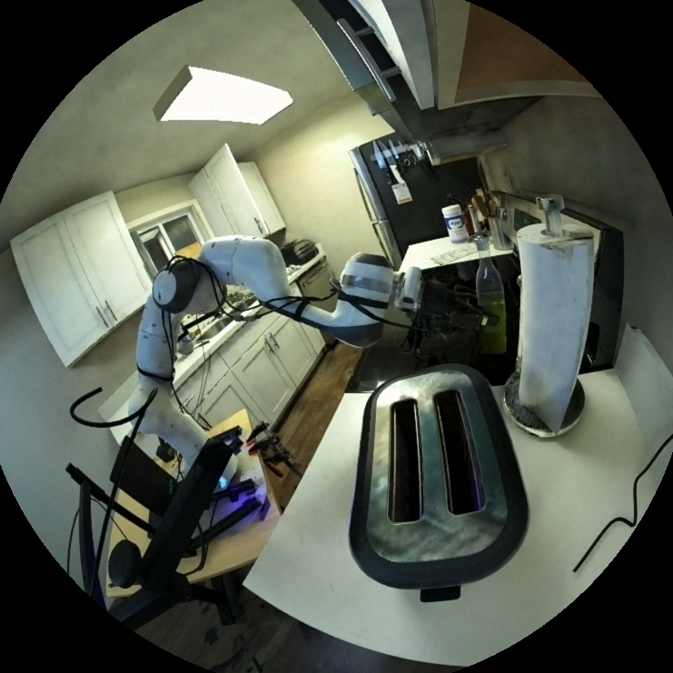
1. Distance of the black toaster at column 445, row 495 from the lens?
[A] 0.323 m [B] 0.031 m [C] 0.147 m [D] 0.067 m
C
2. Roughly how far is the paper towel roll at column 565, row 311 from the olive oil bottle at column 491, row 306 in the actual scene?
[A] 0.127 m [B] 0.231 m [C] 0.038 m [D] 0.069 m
B
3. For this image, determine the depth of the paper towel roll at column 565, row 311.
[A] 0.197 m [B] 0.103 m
A
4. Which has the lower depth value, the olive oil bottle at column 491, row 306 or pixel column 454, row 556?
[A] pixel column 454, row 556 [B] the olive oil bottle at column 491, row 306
A
